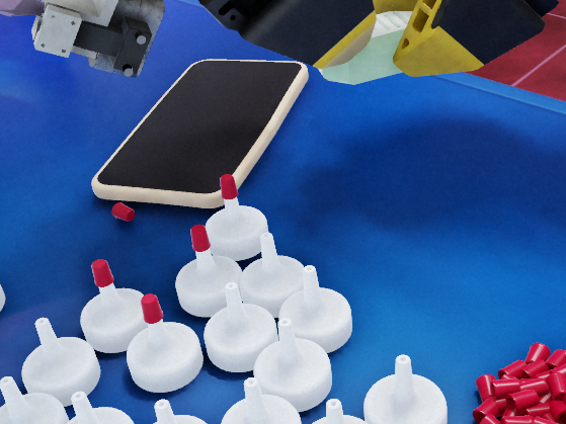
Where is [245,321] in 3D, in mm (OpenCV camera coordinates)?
(-16, 47, 370)

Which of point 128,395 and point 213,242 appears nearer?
point 128,395

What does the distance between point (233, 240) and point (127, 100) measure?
0.19 metres

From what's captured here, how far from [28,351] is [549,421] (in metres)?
0.23

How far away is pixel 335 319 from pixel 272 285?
0.120 feet

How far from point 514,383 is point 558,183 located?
15.2 cm

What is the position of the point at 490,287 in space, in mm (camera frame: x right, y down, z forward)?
(95, 35, 394)

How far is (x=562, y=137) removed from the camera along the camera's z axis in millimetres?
483

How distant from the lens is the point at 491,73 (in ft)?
6.86

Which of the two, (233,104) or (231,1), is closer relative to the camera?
(231,1)

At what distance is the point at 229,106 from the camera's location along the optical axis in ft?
1.74

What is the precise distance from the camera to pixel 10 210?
0.49 meters

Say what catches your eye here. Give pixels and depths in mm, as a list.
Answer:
- black phone (220, 138): 504 mm
- white nozzle (71, 370): 365 mm

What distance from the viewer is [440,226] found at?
1.421 ft

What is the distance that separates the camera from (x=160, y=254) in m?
0.44

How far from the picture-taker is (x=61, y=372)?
0.36 metres

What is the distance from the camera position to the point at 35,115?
57.2cm

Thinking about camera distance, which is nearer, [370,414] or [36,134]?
[370,414]
